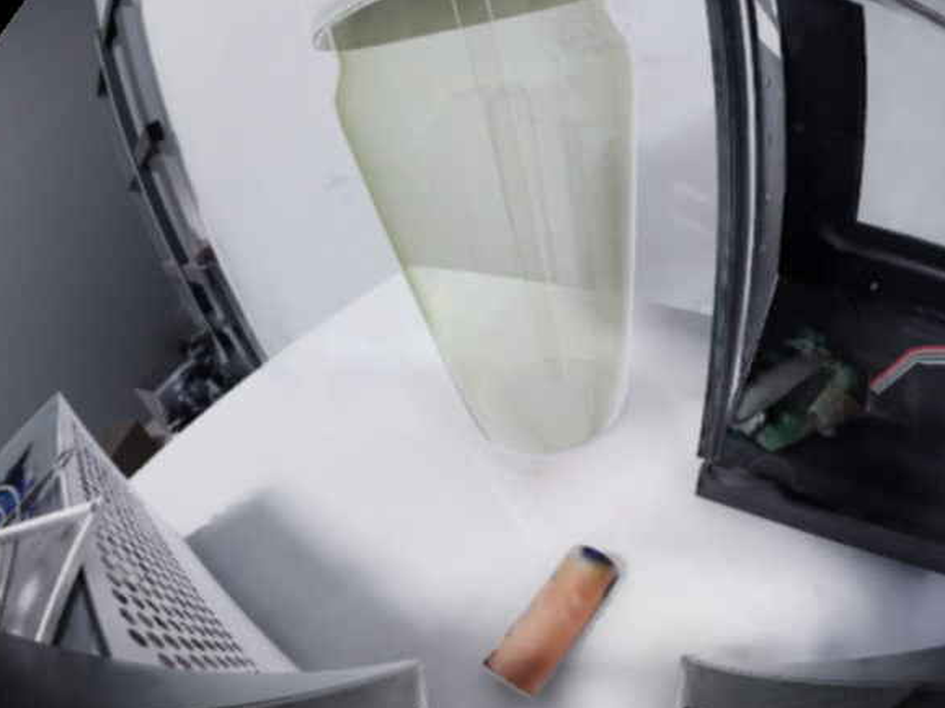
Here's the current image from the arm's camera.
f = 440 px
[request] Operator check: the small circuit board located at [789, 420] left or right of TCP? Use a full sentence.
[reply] The side of the gripper that the small circuit board located at [789, 420] is on is the right.
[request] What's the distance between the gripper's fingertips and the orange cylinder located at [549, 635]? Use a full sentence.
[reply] Measured from the fingertips, the orange cylinder located at [549, 635] is 3.2cm away.
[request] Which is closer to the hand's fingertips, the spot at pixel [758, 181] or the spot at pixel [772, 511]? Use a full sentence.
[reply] Measured against the spot at pixel [758, 181] and the spot at pixel [772, 511], the gripper tips sit closer to the spot at pixel [772, 511].
